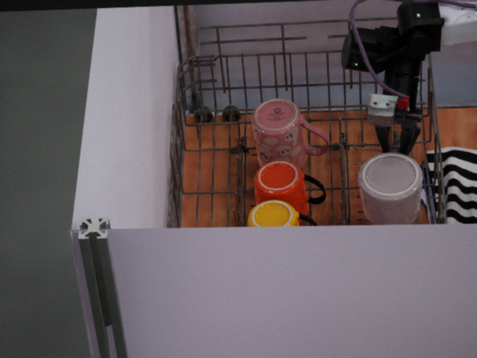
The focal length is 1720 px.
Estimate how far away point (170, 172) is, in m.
2.968
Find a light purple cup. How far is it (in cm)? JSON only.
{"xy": [386, 185], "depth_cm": 273.8}
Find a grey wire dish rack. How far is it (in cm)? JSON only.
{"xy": [230, 112], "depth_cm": 317.7}
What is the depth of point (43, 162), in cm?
425.1
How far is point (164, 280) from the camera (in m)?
1.821
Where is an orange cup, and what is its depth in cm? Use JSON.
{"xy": [267, 179], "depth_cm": 293.2}
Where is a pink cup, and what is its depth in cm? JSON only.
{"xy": [283, 142], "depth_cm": 298.2}
